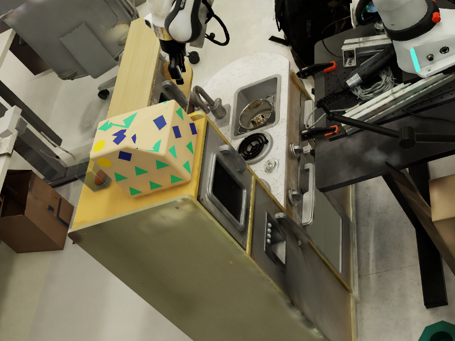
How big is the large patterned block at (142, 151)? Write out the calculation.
Actual size: about 26.4 cm
Edges: (97, 165), (197, 135)
Size in pixels = sqrt((197 - 97)^2 + (165 - 135)^2) = 104 px
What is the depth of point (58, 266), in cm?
352.5
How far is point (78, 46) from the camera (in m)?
3.478
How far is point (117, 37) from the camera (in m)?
3.514
